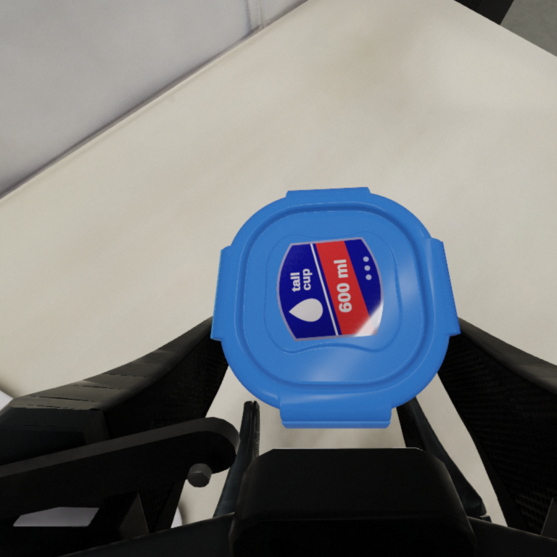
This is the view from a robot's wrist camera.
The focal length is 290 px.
What's the 3D distance the blue lid located at (340, 352) to the spot at (274, 149)?
Answer:
305 mm
If I'm looking through this camera, how far away is the blue lid located at (340, 352)?
Answer:
99 mm
In this image, which is closer: the spot at (410, 416) or the spot at (163, 528)?
Answer:
the spot at (163, 528)
Work out whether the spot at (73, 362) or the spot at (461, 35) is the more distant one.
Answer:
the spot at (461, 35)
Estimate depth: the spot at (274, 149).
Answer:
341 mm
distance camera the spot at (378, 183)
Answer:
314 mm
What's the depth to the spot at (550, 212)?
Answer:
282 mm
